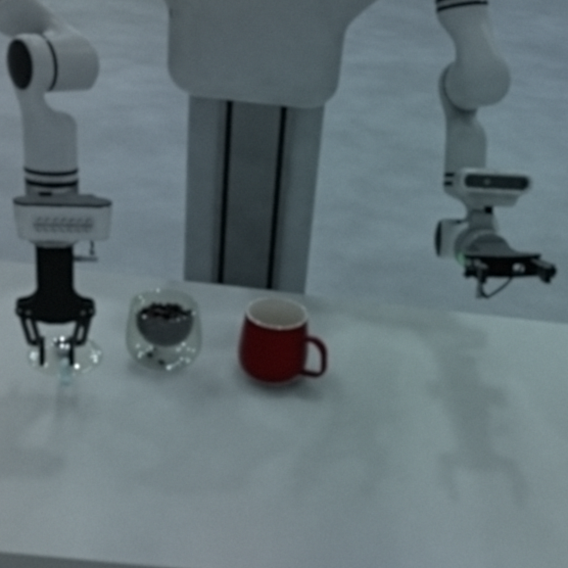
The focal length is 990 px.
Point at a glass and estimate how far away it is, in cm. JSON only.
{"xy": [168, 355], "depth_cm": 123.2}
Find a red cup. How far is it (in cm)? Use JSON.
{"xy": [270, 324], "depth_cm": 130.6}
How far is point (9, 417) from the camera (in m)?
1.14
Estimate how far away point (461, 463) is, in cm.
117.7
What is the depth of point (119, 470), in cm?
108.7
